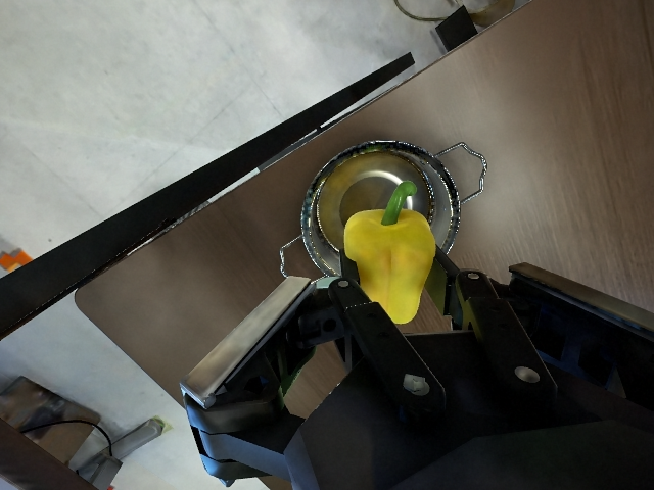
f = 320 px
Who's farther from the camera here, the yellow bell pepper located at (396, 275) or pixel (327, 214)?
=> pixel (327, 214)
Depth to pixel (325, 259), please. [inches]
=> about 8.3 inches
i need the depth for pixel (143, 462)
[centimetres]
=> about 133.3 centimetres
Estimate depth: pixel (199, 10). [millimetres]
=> about 772 millimetres
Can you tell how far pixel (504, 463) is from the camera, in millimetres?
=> about 38 millimetres
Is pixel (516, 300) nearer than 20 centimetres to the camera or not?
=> yes
